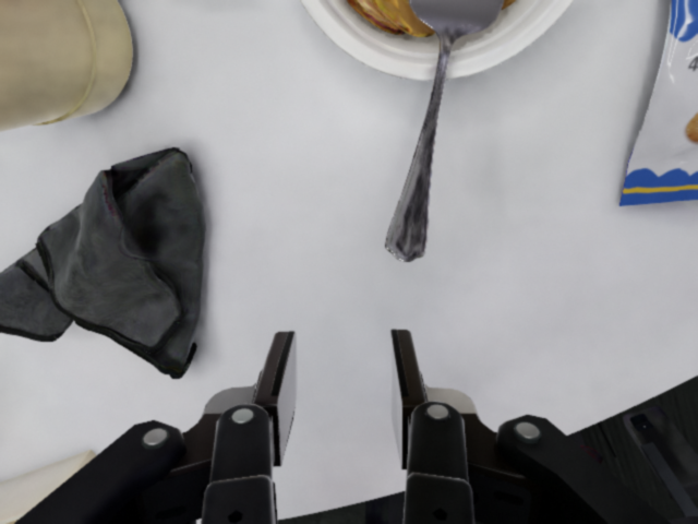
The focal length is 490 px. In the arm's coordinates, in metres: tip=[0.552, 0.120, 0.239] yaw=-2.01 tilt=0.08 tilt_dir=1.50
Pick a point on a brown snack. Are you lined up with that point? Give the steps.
Brown snack: at (388, 27)
Going straight down, the gripper lands at: (368, 188)
Error right in the picture ≈ 0.011 m
Error up in the picture ≈ 0.100 m
Picture right, in the arm's axes = (cos(yaw), sin(yaw)) = (cos(-2.01), sin(-2.01)) = (-0.425, -0.905)
Picture up, in the arm's axes = (-sin(yaw), cos(yaw)) = (0.905, -0.425)
Move = error right * picture right + error up * picture up = 0.011 * (-0.425, -0.905) + 0.100 * (0.905, -0.425) = (0.086, -0.052) m
Goal = tip + move = (0.552, 0.120) + (0.086, -0.052) = (0.638, 0.068) m
Distance to move = sqrt(0.086^2 + (-0.052)^2) = 0.100 m
Lined up (within 0.02 m)? 0.100 >= 0.02, so no
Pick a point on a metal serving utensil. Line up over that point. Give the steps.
Metal serving utensil: at (409, 217)
Going straight down, the gripper lands at: (368, 188)
Error right in the picture ≈ 0.024 m
Error up in the picture ≈ 0.014 m (as if seen from straight overhead; perspective puts the point's pixel below the landing spot)
Picture right, in the arm's axes = (cos(yaw), sin(yaw)) = (cos(-2.01), sin(-2.01)) = (-0.425, -0.905)
Picture up, in the arm's axes = (-sin(yaw), cos(yaw)) = (0.905, -0.425)
Move = error right * picture right + error up * picture up = 0.024 * (-0.425, -0.905) + 0.014 * (0.905, -0.425) = (0.002, -0.028) m
Goal = tip + move = (0.552, 0.120) + (0.002, -0.028) = (0.554, 0.092) m
Distance to move = sqrt(0.002^2 + (-0.028)^2) = 0.028 m
Lined up already (within 0.02 m)? 0.028 >= 0.02, so no
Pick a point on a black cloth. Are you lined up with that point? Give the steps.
Black cloth: at (128, 249)
Going straight down, the gripper lands at: (368, 188)
Error right in the picture ≈ -0.148 m
Error up in the picture ≈ -0.025 m
Picture right, in the arm's axes = (cos(yaw), sin(yaw)) = (cos(-2.01), sin(-2.01)) = (-0.425, -0.905)
Picture up, in the arm's axes = (-sin(yaw), cos(yaw)) = (0.905, -0.425)
Move = error right * picture right + error up * picture up = -0.148 * (-0.425, -0.905) + (-0.025) * (0.905, -0.425) = (0.040, 0.145) m
Goal = tip + move = (0.552, 0.120) + (0.040, 0.145) = (0.592, 0.265) m
Distance to move = sqrt(0.040^2 + 0.145^2) = 0.150 m
Lined up (within 0.02 m)? 0.150 >= 0.02, so no
